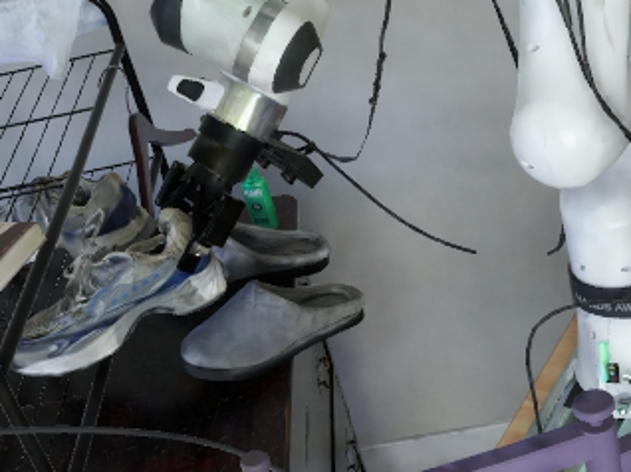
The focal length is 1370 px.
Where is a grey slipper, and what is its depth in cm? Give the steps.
Location: (221, 348)
Endpoints: (247, 283), (289, 360)
Apparent size = sqrt((289 - 247)**2 + (360 - 283)**2) = 88 px
Real size ~ 11.3 cm
Distance = focal length * real size / apparent size = 1370 * 11.3 / 88 = 175.9 cm
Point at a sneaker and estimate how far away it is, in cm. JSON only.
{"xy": [106, 278], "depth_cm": 153.1}
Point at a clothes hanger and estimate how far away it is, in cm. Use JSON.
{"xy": [139, 137], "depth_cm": 188.2}
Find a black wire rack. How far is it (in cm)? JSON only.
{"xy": [34, 280], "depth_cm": 140.0}
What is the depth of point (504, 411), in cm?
269.5
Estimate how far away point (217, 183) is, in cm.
155.6
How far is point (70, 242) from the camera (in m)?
1.778
